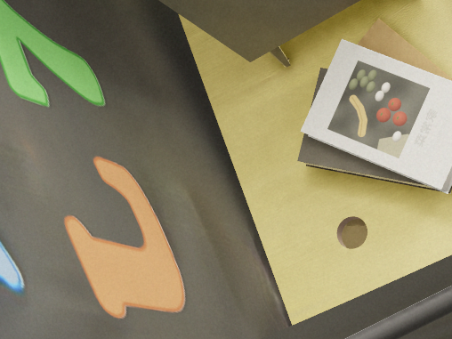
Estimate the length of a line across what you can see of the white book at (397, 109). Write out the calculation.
True size ≈ 17.0 cm
Endpoints: (375, 163), (415, 66)
Size in pixels = √((415 - 375)² + (163 - 66)²) = 105 px
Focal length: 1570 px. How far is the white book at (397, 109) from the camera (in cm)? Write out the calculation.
Distance from the camera = focal length · true size / size in pixels = 1570 · 17.0 / 105 = 254.2 cm
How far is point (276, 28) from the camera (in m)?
2.56
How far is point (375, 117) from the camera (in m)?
2.54
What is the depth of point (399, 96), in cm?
253.5
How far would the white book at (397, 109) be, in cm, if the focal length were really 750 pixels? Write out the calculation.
Distance from the camera = focal length · true size / size in pixels = 750 · 17.0 / 105 = 121.4 cm
